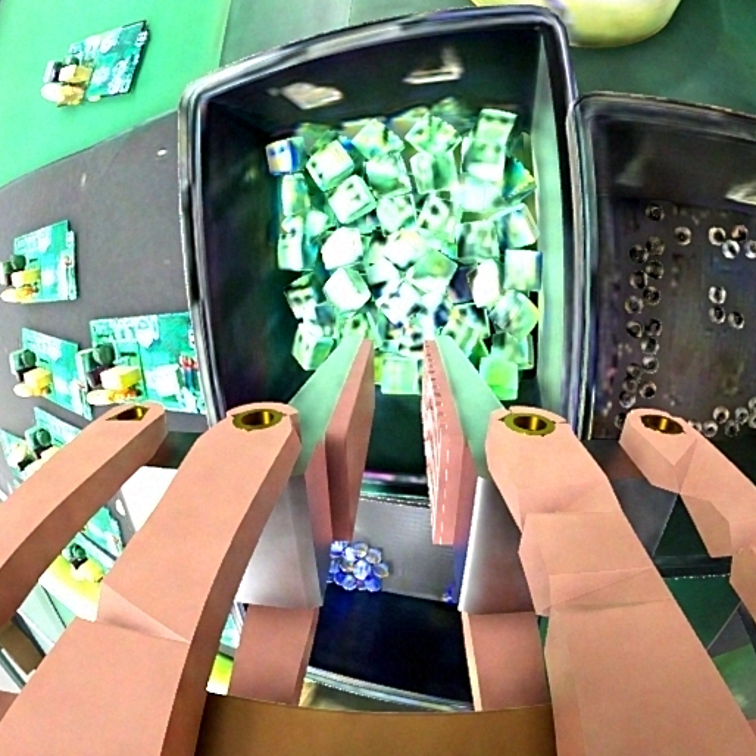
### How far off is the circuit board located at (40, 362) from the hand's fingertips?
A) 0.48m
B) 0.26m
B) 0.26m

### How far off is the surface at (483, 149) from the hand's fingertips?
A) 0.03m
B) 0.27m
C) 0.14m
D) 0.07m
D) 0.07m

### How far off is the green circuit board located at (113, 61) from the hand's fingertips?
A) 0.52m
B) 0.05m
C) 0.24m
D) 0.11m
C) 0.24m

### How far off is the surface at (606, 380) from the hand's fingertips?
A) 0.07m
B) 0.01m
C) 0.02m
D) 0.04m
A) 0.07m

